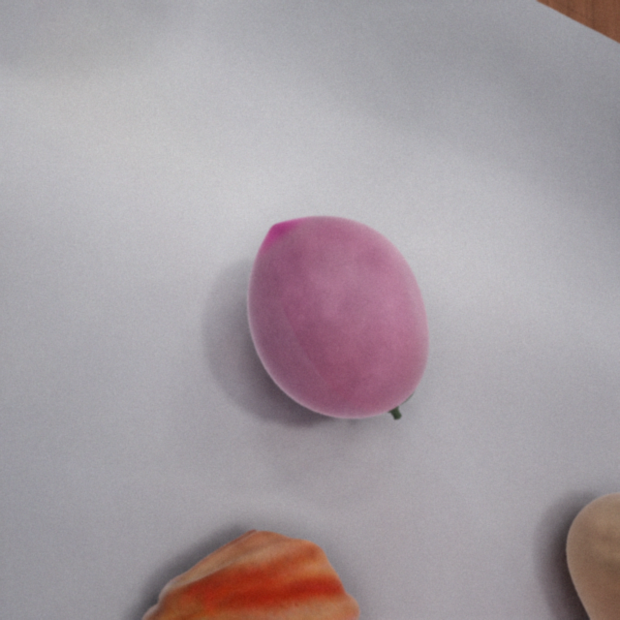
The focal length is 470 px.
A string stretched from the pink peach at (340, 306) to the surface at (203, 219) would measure 0.085 metres.
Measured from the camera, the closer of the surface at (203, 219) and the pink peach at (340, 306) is the pink peach at (340, 306).
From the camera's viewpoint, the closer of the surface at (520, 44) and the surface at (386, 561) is the surface at (386, 561).
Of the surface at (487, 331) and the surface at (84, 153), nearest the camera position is the surface at (84, 153).
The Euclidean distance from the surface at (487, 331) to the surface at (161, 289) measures 0.138 metres.
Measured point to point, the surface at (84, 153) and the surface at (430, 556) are 0.194 metres apart.
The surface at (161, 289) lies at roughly 0.170 metres from the camera.
